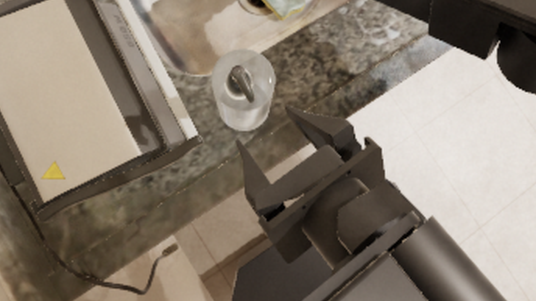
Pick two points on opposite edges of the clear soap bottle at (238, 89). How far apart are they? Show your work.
True span ~ 6.9 cm
Endpoints: (213, 89), (274, 89)
Apparent span = 274 - 213 = 61 px
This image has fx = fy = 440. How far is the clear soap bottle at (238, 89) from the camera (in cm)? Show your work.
Depth = focal length * true span / apparent span = 440 * 6.9 / 61 = 49.8 cm
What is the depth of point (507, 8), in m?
0.428
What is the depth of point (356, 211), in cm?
28.5
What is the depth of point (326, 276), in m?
1.311
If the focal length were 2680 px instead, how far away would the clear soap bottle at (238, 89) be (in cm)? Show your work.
Depth = focal length * true span / apparent span = 2680 * 6.9 / 61 = 303.1 cm
